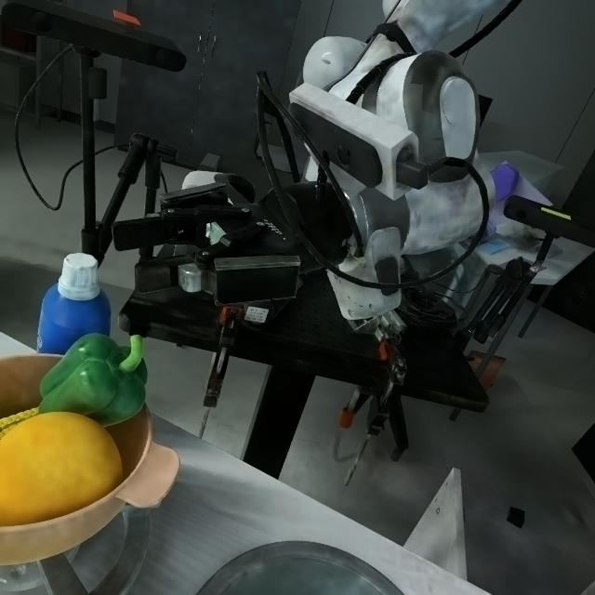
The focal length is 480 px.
Say whether the spot at pixel (284,547) is located less than 200 millimetres from the camera that shot this. Write 1 for yes and 0 for no.

0

What distance is there between the spot at pixel (94,334) and the spot at pixel (121,413)?

roughly 48 millimetres

What is the depth value of the green toy pepper @ (122,372)?

roughly 261 millimetres

What is the Euclidean distance between the green toy pepper @ (122,372) and the spot at pixel (284,547)?

roughly 162 millimetres

From the spot at pixel (490,433), how far is the spot at pixel (167,465)?

roughly 2004 millimetres

Distance of the spot at pixel (167,465) from the lens?

roughly 251 millimetres

Which sits further from the lens, the spot at pixel (121,413) or the spot at pixel (227,451)?

the spot at pixel (227,451)

